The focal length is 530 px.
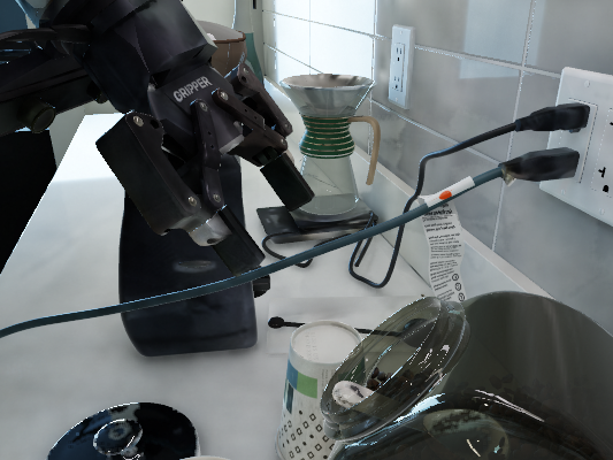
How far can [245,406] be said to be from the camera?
52.6cm

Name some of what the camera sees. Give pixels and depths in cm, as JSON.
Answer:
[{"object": "black coffee scale", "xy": [320, 227], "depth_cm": 85.4}, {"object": "pour-over coffee maker", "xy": [323, 131], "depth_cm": 84.2}]

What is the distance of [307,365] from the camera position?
0.415 metres

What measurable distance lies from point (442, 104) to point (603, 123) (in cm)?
27.6

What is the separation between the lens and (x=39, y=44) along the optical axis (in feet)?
2.360

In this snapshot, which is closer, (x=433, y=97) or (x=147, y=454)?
(x=147, y=454)

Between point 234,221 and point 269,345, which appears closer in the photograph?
point 234,221

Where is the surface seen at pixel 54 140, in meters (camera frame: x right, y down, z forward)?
(-0.833, -0.295, 1.753)

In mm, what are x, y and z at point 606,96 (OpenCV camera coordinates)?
(239, -107, 419)

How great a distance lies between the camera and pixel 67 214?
3.195 ft

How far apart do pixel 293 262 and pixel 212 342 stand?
179 mm

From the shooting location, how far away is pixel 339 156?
0.854 m

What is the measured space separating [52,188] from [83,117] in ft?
2.412

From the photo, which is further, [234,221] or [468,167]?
[468,167]

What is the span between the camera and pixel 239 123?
1.111 ft

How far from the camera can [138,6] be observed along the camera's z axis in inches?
10.90

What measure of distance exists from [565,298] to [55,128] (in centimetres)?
168.3

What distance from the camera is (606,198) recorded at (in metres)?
0.430
